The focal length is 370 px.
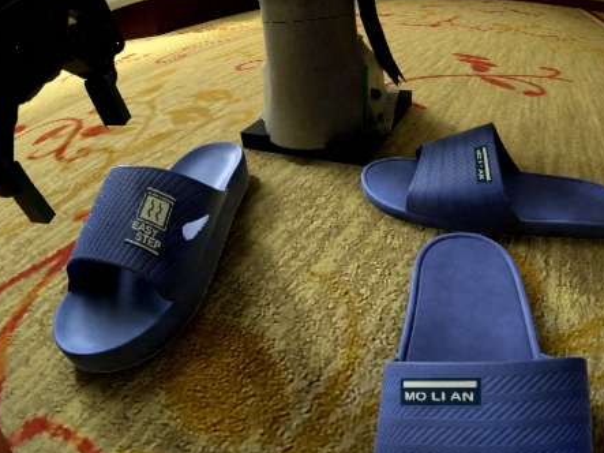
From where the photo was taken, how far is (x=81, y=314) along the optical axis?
0.789 ft

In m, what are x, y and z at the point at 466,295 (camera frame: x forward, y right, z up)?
(0.215, 0.103, -0.047)

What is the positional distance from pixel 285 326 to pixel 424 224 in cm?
14.2

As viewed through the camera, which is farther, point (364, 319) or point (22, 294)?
point (22, 294)

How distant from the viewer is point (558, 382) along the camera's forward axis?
0.357 ft

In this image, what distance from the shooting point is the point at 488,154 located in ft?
0.850

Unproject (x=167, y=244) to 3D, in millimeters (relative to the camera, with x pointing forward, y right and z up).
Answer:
(240, -92, -15)

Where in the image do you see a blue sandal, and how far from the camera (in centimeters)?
[132,231], 23.7 centimeters

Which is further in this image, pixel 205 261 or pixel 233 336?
pixel 205 261

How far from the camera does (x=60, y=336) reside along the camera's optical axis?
8.53 inches

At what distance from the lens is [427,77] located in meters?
0.627

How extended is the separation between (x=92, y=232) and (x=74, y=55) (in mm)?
124

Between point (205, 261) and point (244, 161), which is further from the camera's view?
point (244, 161)

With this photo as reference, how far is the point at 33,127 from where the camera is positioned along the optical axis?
759 mm

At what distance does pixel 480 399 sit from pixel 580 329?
5.08 inches

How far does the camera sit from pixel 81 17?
0.192 meters

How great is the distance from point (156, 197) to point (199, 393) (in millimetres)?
137

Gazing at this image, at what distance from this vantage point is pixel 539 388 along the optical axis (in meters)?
0.111
